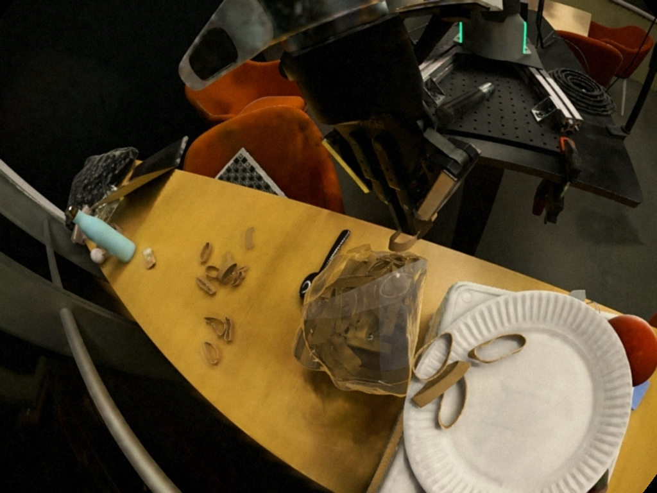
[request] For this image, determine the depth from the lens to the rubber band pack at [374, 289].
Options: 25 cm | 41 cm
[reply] 25 cm
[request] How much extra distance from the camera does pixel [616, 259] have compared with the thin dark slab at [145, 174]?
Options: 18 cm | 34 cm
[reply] 18 cm
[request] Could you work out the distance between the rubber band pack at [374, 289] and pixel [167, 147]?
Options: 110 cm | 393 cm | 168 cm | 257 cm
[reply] 110 cm
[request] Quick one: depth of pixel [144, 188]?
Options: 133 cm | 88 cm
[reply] 88 cm
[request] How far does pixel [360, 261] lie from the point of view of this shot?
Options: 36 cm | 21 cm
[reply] 36 cm
